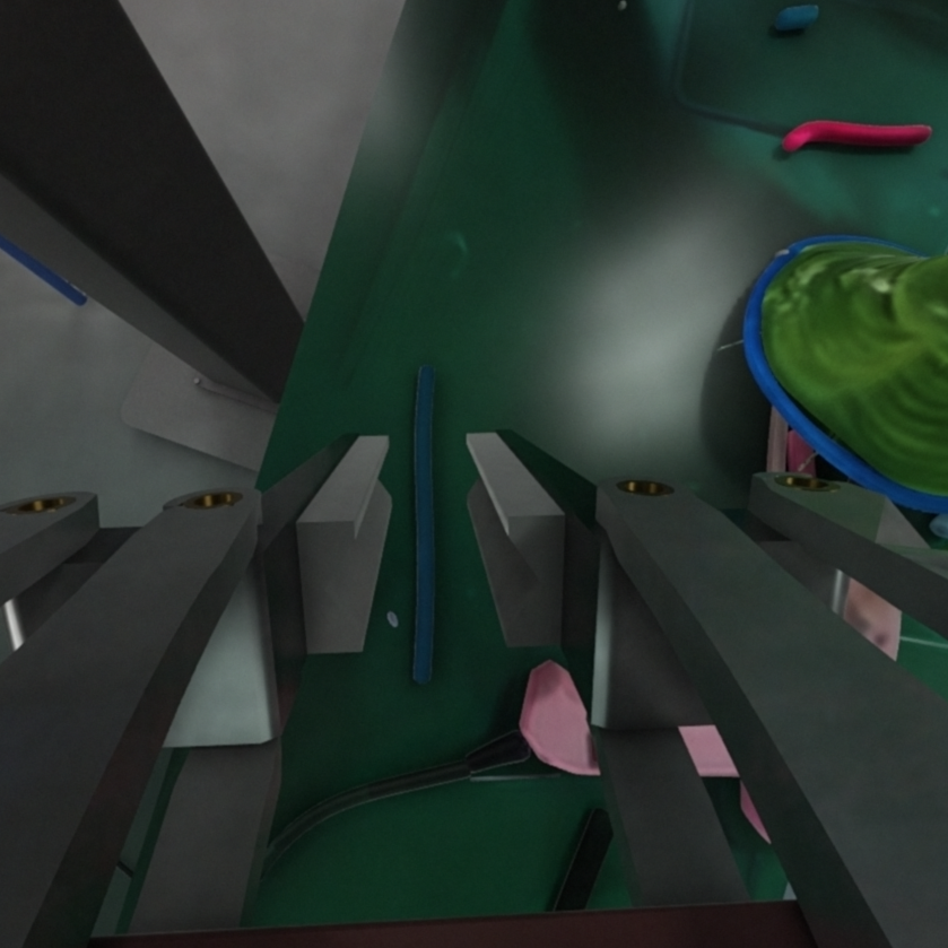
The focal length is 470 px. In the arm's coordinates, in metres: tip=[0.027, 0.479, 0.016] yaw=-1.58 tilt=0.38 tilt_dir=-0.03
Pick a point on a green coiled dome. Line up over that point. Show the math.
Green coiled dome: at (892, 338)
Where the gripper would land: (427, 488)
Gap right in the image ≈ 0.155 m
Gap up in the image ≈ 0.042 m
Image right, in the arm's axes = (cos(yaw), sin(yaw)) = (cos(-1.58), sin(-1.58)) = (-0.009, -1.000)
Image up, in the arm's axes = (-sin(yaw), cos(yaw)) = (1.000, -0.009)
Move = gap right * image right + gap up * image up = 0.155 * (-0.009, -1.000) + 0.042 * (1.000, -0.009) = (0.041, -0.155) m
Goal = tip + move = (0.027, 0.479) + (0.041, -0.155) = (0.068, 0.324) m
Distance to move = sqrt(0.041^2 + (-0.155)^2) = 0.160 m
Already lined up (within 0.02 m)? 0.160 >= 0.02, so no
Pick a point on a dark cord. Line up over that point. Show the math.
Dark cord: at (340, 803)
Where the gripper would land: (427, 488)
Gap right in the image ≈ -0.032 m
Gap up in the image ≈ -0.102 m
Image right, in the arm's axes = (cos(yaw), sin(yaw)) = (cos(-1.58), sin(-1.58)) = (-0.009, -1.000)
Image up, in the arm's axes = (-sin(yaw), cos(yaw)) = (1.000, -0.009)
Move = gap right * image right + gap up * image up = -0.032 * (-0.009, -1.000) + (-0.102) * (1.000, -0.009) = (-0.102, 0.033) m
Goal = tip + move = (0.027, 0.479) + (-0.102, 0.033) = (-0.075, 0.512) m
Distance to move = sqrt((-0.102)^2 + 0.033^2) = 0.107 m
Already lined up (within 0.02 m)? 0.107 >= 0.02, so no
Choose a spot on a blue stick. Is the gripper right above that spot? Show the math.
Blue stick: at (424, 556)
Where the gripper would land: (427, 488)
Gap right in the image ≈ -0.002 m
Gap up in the image ≈ -0.024 m
Image right, in the arm's axes = (cos(yaw), sin(yaw)) = (cos(-1.58), sin(-1.58)) = (-0.009, -1.000)
Image up, in the arm's axes = (-sin(yaw), cos(yaw)) = (1.000, -0.009)
Move = gap right * image right + gap up * image up = -0.002 * (-0.009, -1.000) + (-0.024) * (1.000, -0.009) = (-0.024, 0.002) m
Goal = tip + move = (0.027, 0.479) + (-0.024, 0.002) = (0.003, 0.481) m
Distance to move = sqrt((-0.024)^2 + 0.002^2) = 0.024 m
Lined up (within 0.02 m)? 0.024 >= 0.02, so no
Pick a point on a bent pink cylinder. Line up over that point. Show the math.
Bent pink cylinder: at (799, 137)
Where the gripper would land: (427, 488)
Gap right in the image ≈ 0.166 m
Gap up in the image ≈ 0.147 m
Image right, in the arm's axes = (cos(yaw), sin(yaw)) = (cos(-1.58), sin(-1.58)) = (-0.009, -1.000)
Image up, in the arm's axes = (-sin(yaw), cos(yaw)) = (1.000, -0.009)
Move = gap right * image right + gap up * image up = 0.166 * (-0.009, -1.000) + 0.147 * (1.000, -0.009) = (0.146, -0.167) m
Goal = tip + move = (0.027, 0.479) + (0.146, -0.167) = (0.173, 0.312) m
Distance to move = sqrt(0.146^2 + (-0.167)^2) = 0.222 m
Already lined up (within 0.02 m)? 0.222 >= 0.02, so no
